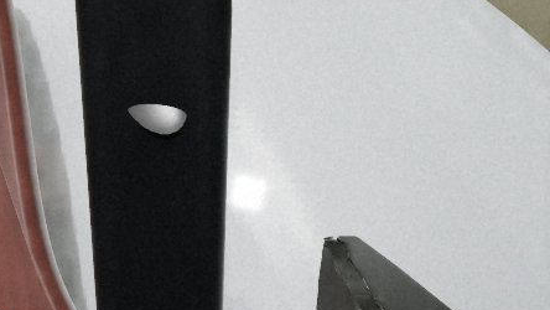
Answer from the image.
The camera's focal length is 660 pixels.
Ignoring left-right and up-down, how far ahead of the fingers along the gripper's pointing direction is the point at (330, 156)? No need to be exact. Spell it out.
fifteen centimetres
is the point at (330, 156) on the gripper's right side
Write 1 for yes and 0 for no.
1
